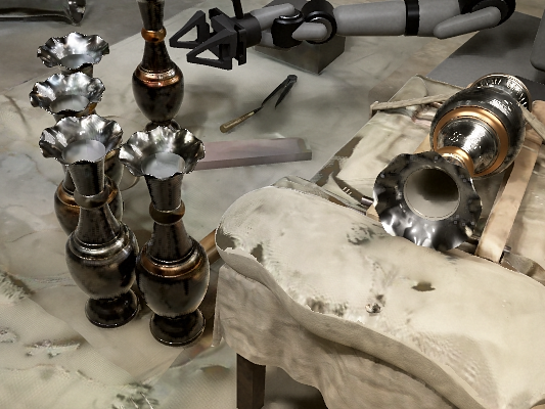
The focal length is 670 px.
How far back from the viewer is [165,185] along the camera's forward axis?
0.762m

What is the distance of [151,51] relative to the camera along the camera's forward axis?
117.8cm

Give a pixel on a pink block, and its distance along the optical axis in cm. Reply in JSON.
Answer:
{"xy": [229, 152], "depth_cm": 124.6}

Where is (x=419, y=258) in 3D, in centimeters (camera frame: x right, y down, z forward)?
(13.0, 4.8, 60.2)

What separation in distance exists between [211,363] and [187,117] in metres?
0.606

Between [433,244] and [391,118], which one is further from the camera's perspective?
[391,118]

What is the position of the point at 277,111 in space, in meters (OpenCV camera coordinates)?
(0.010, -0.191, 1.393)

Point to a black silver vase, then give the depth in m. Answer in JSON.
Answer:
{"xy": [453, 207], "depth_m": 0.615}

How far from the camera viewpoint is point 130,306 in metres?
0.959

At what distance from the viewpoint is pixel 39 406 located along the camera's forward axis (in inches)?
33.44

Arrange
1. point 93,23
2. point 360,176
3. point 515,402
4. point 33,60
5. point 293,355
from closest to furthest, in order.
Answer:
point 515,402
point 293,355
point 360,176
point 33,60
point 93,23

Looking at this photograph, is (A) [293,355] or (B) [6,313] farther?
(B) [6,313]

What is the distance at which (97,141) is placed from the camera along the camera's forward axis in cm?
81.3

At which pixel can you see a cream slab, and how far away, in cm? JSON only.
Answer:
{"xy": [341, 286], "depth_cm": 58.2}

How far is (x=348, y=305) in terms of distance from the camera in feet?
1.888

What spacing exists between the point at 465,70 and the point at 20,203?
0.799 metres

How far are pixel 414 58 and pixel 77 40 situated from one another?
0.874 metres

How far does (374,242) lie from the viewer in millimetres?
615

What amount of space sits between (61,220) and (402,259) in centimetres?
54.6

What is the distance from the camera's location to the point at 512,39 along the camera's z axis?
4.142 feet
